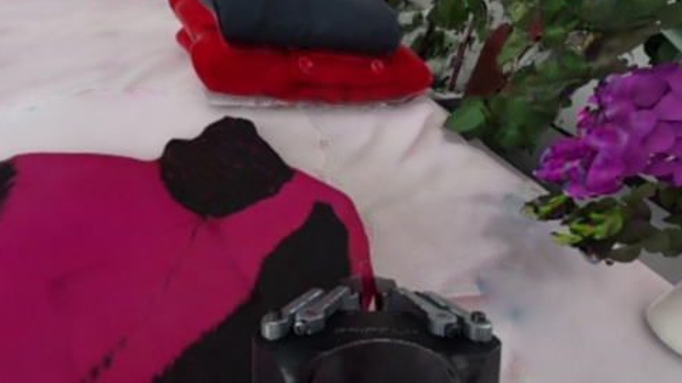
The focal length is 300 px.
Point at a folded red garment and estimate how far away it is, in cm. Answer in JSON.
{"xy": [228, 68], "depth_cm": 40.1}
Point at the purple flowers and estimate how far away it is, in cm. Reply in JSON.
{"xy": [630, 115], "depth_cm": 25.0}
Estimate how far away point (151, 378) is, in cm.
20.7
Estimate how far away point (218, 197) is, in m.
0.33
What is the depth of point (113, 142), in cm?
37.3
